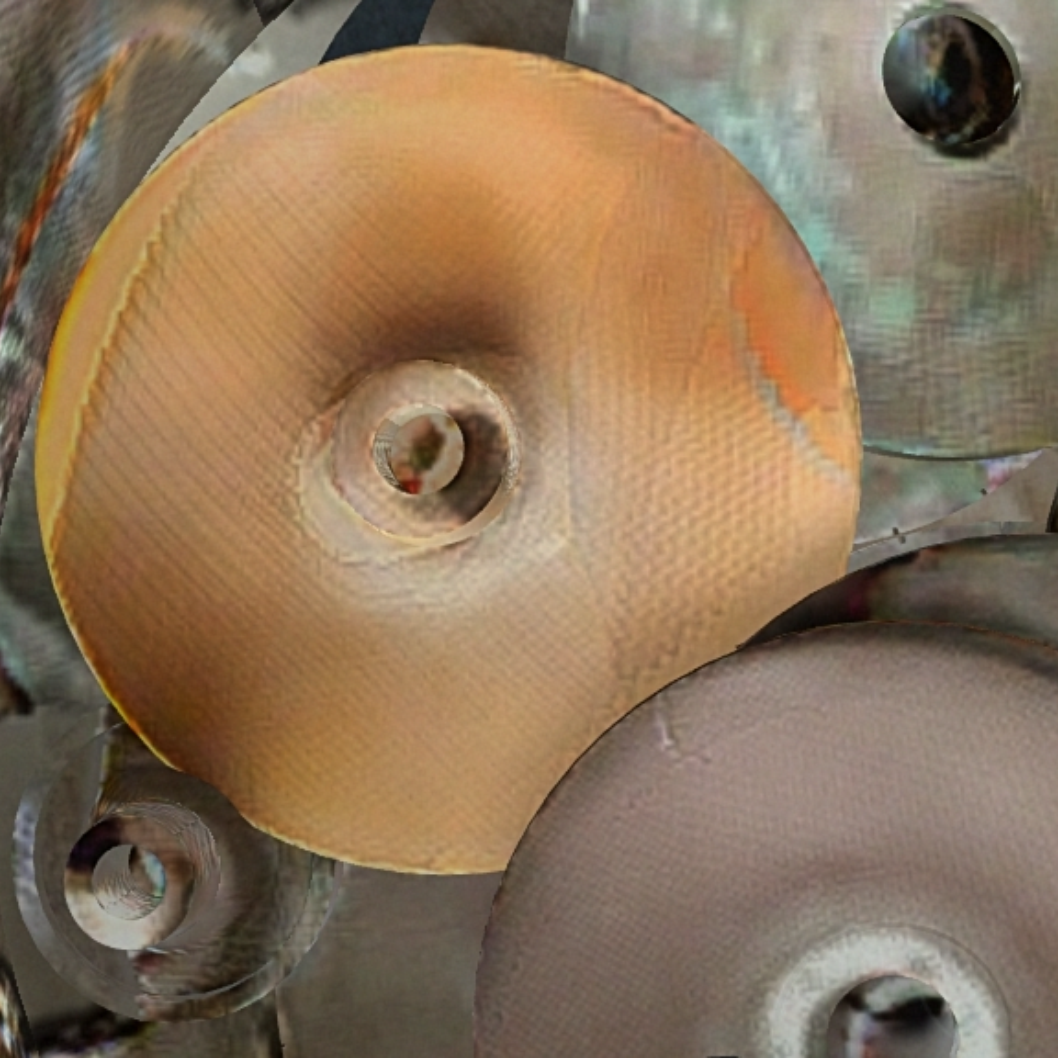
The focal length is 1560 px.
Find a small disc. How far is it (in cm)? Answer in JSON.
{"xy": [157, 921], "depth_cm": 18.6}
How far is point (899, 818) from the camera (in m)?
0.19
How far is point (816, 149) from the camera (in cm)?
20.5
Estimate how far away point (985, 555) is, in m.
0.19
